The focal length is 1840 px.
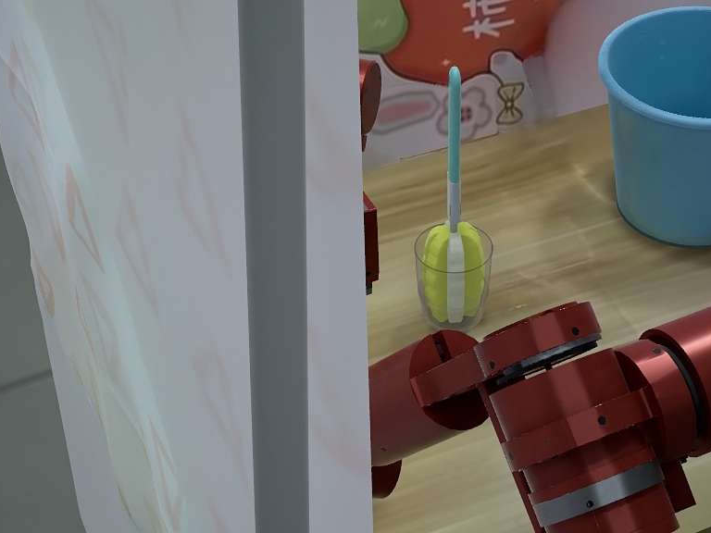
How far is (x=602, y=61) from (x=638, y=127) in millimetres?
79

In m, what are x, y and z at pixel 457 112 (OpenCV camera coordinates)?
(0.090, -0.135, 1.609)

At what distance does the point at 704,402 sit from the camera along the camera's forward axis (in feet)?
3.52

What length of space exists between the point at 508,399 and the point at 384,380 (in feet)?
0.47

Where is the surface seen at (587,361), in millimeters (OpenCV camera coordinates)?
(133, 54, 1050)

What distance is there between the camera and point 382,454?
1.23 m

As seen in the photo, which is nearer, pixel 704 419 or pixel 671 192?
pixel 704 419

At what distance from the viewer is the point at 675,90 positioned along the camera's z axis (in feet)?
6.25

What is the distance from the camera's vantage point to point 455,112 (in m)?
1.61

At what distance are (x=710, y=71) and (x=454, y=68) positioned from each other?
1.355ft

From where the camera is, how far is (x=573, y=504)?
104.0 centimetres

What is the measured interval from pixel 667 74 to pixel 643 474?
0.92m

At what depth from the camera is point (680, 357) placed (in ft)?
3.56

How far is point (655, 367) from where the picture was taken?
1066mm

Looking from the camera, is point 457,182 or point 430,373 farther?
point 457,182

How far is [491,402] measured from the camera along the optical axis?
1115mm

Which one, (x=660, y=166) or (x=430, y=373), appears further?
(x=660, y=166)
